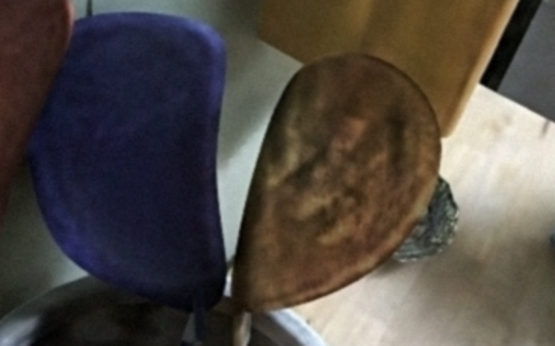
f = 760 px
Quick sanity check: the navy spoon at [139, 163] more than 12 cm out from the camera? yes
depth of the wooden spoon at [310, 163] about 24.2 cm
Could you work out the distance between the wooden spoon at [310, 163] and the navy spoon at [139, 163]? about 5.3 cm
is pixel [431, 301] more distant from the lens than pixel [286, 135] yes
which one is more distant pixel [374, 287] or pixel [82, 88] pixel [374, 287]
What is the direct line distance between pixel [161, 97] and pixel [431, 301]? about 31.4 cm
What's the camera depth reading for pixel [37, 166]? about 22.5 cm
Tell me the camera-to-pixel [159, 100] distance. about 23.7 cm
